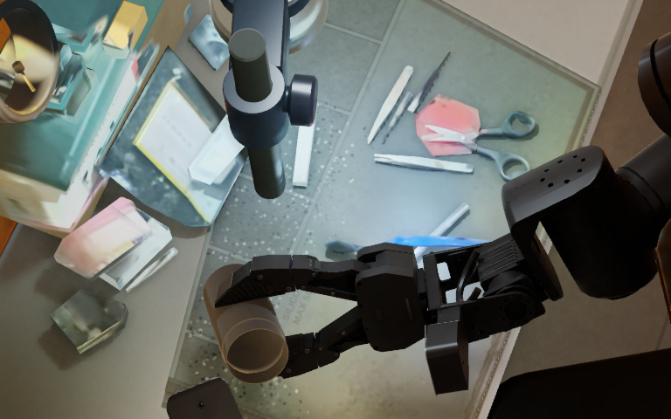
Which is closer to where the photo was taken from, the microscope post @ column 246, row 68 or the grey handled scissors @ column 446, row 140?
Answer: The microscope post.
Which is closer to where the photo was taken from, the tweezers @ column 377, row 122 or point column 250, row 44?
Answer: Point column 250, row 44.
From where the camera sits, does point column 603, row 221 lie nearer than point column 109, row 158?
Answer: Yep.
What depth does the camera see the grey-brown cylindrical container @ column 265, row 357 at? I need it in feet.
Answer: 4.7 feet.
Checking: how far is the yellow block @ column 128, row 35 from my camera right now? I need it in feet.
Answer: 4.9 feet.
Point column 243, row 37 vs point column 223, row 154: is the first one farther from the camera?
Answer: Nope.
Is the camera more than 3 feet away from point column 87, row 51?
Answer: Yep.
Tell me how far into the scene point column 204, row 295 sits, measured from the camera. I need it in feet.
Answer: 4.8 feet.
